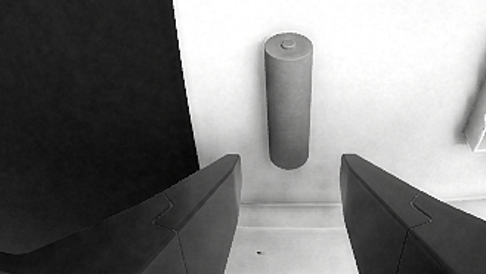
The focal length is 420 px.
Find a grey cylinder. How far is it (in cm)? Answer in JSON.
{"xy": [284, 51], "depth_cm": 12.5}
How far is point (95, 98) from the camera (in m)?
0.160
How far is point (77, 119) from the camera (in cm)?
16.8
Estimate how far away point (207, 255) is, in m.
0.082
